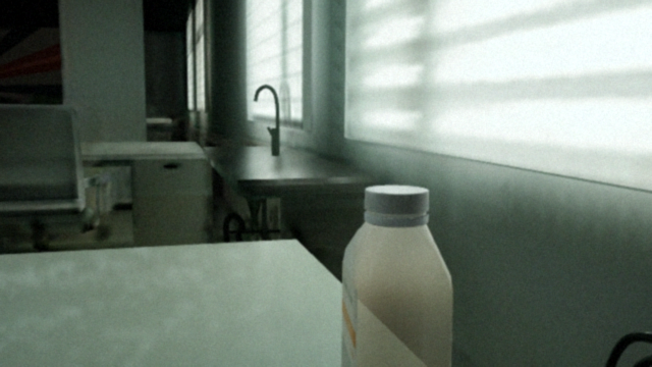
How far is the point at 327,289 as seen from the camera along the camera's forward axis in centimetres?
90.2

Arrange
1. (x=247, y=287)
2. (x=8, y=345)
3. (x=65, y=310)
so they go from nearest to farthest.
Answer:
(x=8, y=345) < (x=65, y=310) < (x=247, y=287)

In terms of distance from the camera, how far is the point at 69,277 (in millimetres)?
950

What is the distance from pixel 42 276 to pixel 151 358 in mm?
400

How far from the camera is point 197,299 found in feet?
2.790

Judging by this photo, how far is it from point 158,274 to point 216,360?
35.9 centimetres

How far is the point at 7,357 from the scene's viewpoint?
25.64 inches

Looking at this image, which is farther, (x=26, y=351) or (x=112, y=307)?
(x=112, y=307)

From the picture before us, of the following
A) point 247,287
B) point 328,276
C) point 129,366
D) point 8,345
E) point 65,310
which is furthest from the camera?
point 328,276

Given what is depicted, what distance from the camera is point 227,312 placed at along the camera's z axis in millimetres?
797

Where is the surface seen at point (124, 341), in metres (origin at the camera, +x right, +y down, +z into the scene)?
(-0.231, 0.181, 0.699)

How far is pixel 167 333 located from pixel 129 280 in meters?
0.245

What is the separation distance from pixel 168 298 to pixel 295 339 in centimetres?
23.9

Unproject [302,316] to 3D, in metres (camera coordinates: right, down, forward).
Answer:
(-0.031, 0.171, 0.784)

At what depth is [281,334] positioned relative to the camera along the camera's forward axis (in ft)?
2.365

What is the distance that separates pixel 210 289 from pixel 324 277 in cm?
18.0

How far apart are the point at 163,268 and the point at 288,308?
11.51 inches

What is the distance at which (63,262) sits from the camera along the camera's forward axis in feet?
3.415

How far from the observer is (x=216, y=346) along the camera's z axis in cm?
68.6

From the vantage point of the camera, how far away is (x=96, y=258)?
1070 mm

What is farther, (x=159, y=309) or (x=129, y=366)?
(x=159, y=309)

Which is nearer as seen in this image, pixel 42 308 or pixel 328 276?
pixel 42 308

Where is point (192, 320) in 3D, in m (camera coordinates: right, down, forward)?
(-0.169, 0.172, 0.766)
